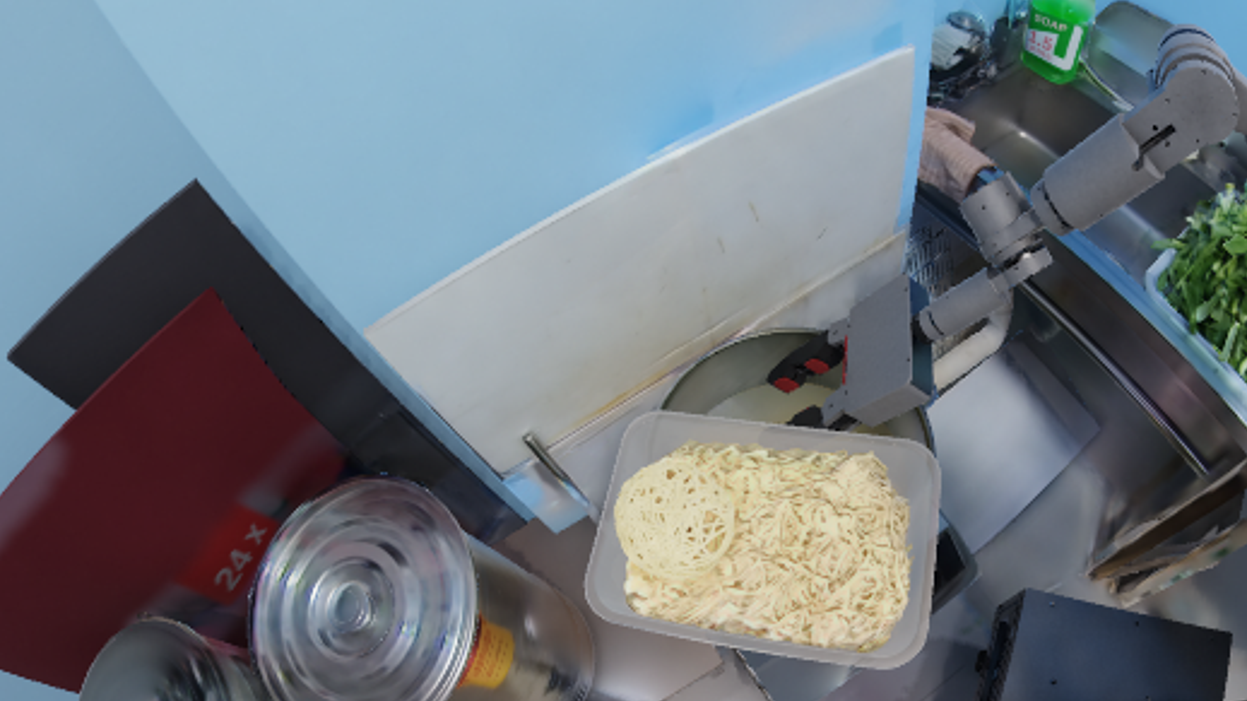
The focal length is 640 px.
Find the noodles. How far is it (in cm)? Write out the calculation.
Location: (682, 523)
Edges: (674, 462), (674, 580)
Apparent size = 580 - 462 = 118 px
Real size ≈ 13.5 cm
Depth = focal length * real size / apparent size = 640 * 13.5 / 118 = 73.2 cm
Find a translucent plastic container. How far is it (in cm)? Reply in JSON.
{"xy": [918, 466], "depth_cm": 69.0}
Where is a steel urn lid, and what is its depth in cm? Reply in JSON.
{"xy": [371, 678], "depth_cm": 65.9}
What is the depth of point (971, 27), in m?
1.040
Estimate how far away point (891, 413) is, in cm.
72.5
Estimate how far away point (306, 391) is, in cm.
75.5
